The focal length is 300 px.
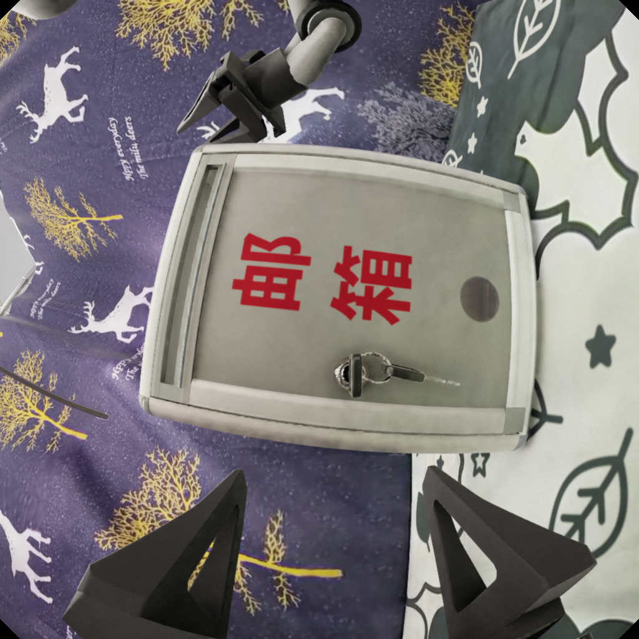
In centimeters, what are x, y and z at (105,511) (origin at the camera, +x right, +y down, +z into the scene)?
(-33.5, 30.0, 31.9)

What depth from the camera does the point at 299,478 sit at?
0.39 metres

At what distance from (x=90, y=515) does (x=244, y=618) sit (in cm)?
27.6

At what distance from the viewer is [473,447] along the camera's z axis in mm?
169

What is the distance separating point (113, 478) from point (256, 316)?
1.505 feet

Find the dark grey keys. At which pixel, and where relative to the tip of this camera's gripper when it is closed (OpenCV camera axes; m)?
(354, 370), offset (0.010, -0.041, 0.033)

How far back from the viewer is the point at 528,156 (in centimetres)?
19.3

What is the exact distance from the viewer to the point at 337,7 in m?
0.16

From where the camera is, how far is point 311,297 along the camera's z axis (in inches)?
7.23

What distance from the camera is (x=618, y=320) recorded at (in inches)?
4.24

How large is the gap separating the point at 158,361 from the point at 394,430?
0.511ft

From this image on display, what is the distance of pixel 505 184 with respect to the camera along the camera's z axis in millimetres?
193

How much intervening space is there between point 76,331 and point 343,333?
77.1 centimetres

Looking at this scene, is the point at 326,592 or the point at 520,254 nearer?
the point at 520,254

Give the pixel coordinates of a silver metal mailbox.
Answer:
[297,218]

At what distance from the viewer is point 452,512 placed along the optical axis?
3.22 inches

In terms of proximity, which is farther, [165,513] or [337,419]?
[165,513]

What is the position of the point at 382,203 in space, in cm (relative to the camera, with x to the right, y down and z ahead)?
(4.3, -7.9, 19.3)

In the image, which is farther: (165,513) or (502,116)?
(165,513)
